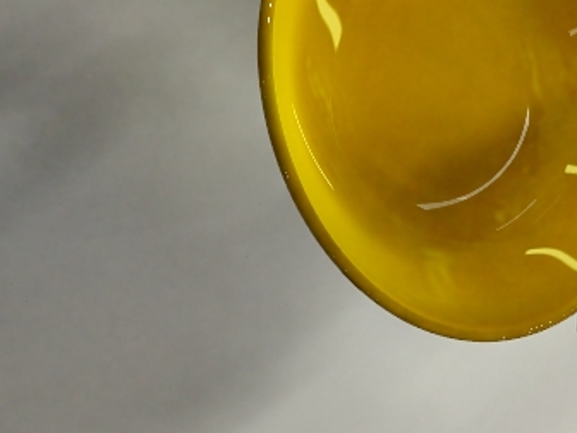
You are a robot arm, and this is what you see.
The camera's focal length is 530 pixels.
[request] What's the z-distance of the point at (546, 315) from the camera?
[reply] 13.9 cm.
[request] Tell me which of the point at (335, 24) and the yellow bowl @ (493, 141) sits nearer to the lens.
[reply] The point at (335, 24).
[request] How far away from the viewer does the point at (318, 95) sit?
[reply] 14.7 cm.
[request] Which of the point at (354, 162) and the point at (533, 330) is the camera farther from?
[reply] The point at (354, 162).
[request] Range to the point at (447, 306)?
[reply] 13.4 cm.
[request] Estimate how far the point at (318, 95) lies from the yellow bowl @ (493, 141) in the physical scene.
[reply] 7.0 cm.
[request] What's the camera depth reading for the point at (437, 33)?
[reply] 16.3 cm.
[request] What is the distance between the point at (546, 315) and the point at (533, 330), measured point to point?
[reply] 0.9 cm.
